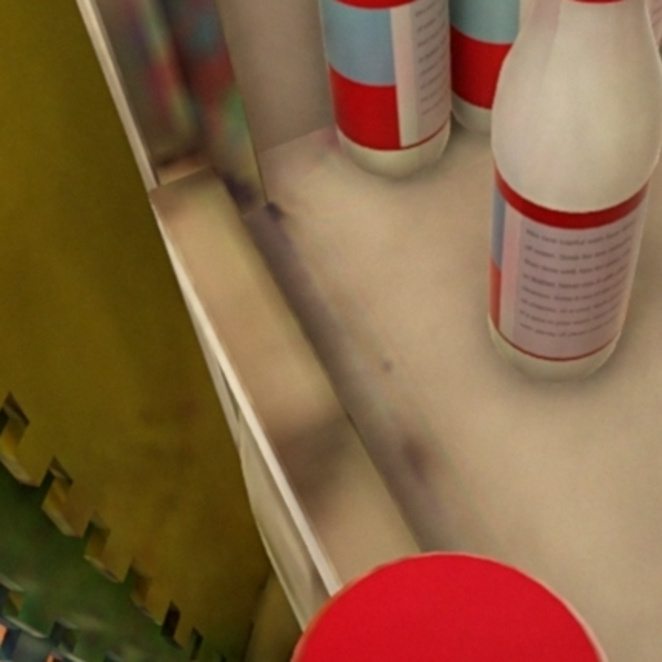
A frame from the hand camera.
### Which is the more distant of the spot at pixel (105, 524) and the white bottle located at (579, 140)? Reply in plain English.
Between the spot at pixel (105, 524) and the white bottle located at (579, 140), the one lying at greater depth is the spot at pixel (105, 524).

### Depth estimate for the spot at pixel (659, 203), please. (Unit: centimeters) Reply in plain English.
Along the camera's viewing axis, the spot at pixel (659, 203) is 35 cm out.

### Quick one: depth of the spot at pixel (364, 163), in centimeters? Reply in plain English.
Along the camera's viewing axis, the spot at pixel (364, 163) is 36 cm out.

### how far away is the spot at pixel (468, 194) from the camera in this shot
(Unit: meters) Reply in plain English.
The distance from the camera to the spot at pixel (468, 194) is 0.36 m.

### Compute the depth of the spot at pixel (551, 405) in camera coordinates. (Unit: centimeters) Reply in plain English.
From the lens, the spot at pixel (551, 405) is about 31 cm away.

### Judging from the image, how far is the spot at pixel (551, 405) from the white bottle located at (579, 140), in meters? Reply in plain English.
The 3D distance between the spot at pixel (551, 405) and the white bottle located at (579, 140) comes to 0.11 m.

